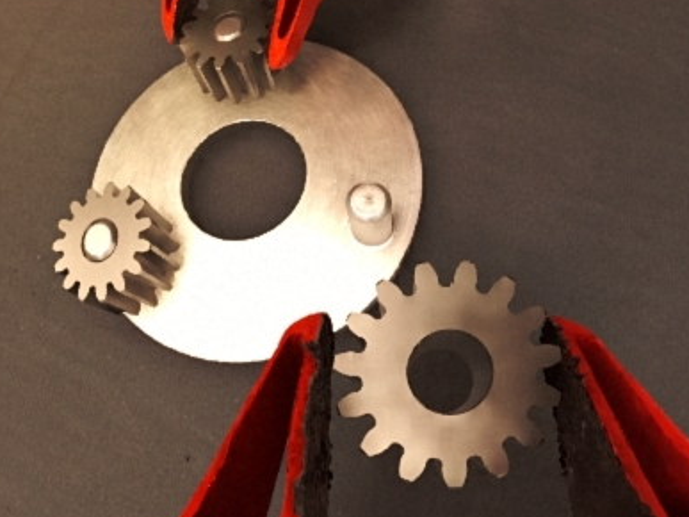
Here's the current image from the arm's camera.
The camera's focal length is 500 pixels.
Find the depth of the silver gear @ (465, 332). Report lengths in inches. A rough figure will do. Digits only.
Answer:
3
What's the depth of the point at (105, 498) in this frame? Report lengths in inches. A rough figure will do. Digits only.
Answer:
7
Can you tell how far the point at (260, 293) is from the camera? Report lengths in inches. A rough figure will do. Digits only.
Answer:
7
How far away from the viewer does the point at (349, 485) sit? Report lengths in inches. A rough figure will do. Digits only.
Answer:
6
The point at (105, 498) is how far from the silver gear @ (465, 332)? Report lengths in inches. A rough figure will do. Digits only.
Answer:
6
